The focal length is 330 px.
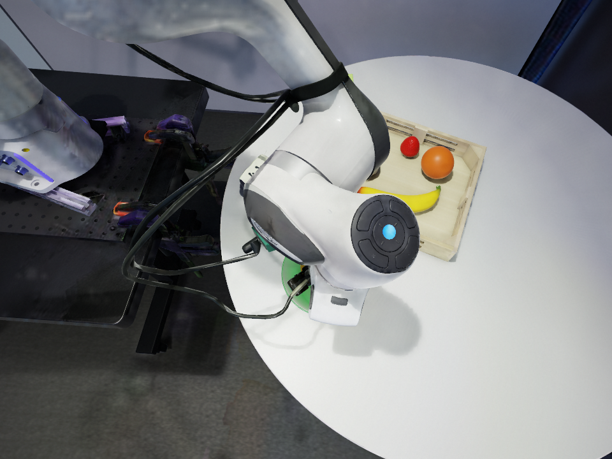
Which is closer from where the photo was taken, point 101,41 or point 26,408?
point 26,408

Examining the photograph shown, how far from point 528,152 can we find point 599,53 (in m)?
0.736

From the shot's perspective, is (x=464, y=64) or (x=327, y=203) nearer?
(x=327, y=203)

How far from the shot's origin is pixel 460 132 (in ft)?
2.646

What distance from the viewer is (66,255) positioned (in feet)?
2.183

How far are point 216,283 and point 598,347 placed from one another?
1264 mm

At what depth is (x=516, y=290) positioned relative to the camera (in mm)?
623

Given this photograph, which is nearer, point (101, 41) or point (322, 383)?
point (322, 383)

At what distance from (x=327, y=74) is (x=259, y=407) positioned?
48.13 inches

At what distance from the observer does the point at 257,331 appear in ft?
2.025

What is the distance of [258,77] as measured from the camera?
1.650m

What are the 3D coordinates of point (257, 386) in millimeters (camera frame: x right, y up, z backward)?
(-172, -581, -1257)

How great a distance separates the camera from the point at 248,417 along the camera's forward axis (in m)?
1.215

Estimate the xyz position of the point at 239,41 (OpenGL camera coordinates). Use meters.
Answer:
(-0.284, 0.824, -1.495)

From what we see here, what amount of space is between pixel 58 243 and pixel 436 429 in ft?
2.476

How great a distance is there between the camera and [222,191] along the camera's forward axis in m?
1.653

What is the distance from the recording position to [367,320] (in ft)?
2.017
